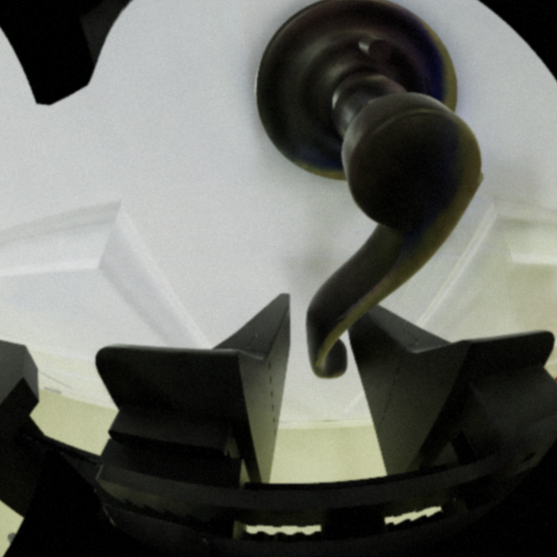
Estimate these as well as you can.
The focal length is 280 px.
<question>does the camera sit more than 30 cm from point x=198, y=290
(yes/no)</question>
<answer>No</answer>
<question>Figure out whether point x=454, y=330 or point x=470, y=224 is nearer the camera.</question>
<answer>Point x=470, y=224</answer>
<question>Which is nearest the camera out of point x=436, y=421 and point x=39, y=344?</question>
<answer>Point x=436, y=421</answer>
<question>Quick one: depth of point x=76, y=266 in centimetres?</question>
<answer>15.2 cm</answer>
